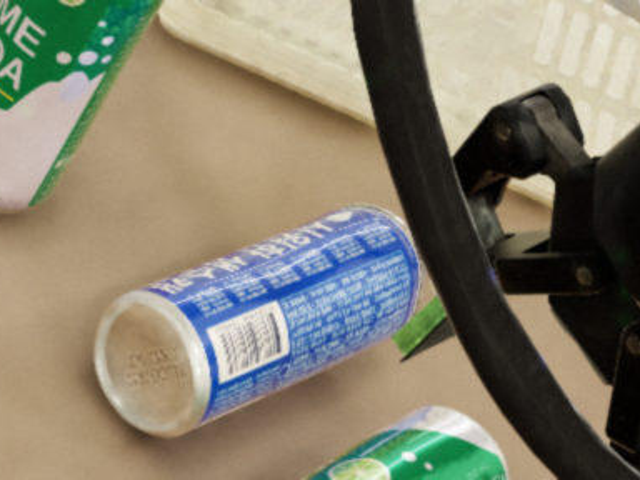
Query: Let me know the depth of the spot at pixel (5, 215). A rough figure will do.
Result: From where the picture was taken, the spot at pixel (5, 215) is about 1.03 m away.
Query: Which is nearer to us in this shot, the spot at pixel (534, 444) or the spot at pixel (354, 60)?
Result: In the comparison between the spot at pixel (534, 444) and the spot at pixel (354, 60), the closer to the camera is the spot at pixel (534, 444).
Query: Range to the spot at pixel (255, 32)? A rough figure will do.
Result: By my estimate, the spot at pixel (255, 32) is 1.14 m from the camera.
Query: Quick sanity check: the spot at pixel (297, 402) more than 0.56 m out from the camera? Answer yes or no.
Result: yes
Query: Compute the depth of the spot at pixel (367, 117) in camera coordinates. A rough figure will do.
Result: In this image, the depth of the spot at pixel (367, 117) is roughly 1.16 m.
